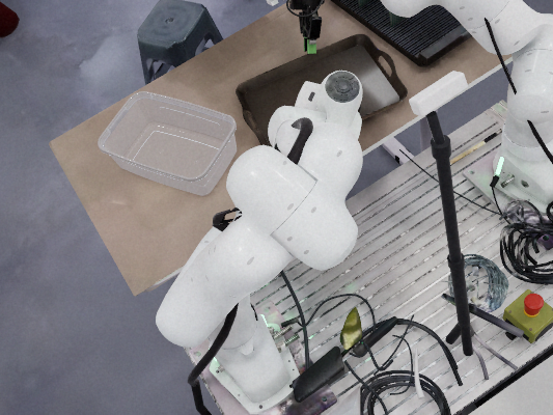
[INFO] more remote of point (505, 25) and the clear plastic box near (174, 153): The clear plastic box near (174, 153).
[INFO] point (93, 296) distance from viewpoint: 2.7 m.
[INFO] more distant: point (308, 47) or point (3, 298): Point (3, 298).
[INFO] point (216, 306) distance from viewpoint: 1.2 m.
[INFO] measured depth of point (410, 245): 1.7 m.
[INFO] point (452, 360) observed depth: 1.5 m.
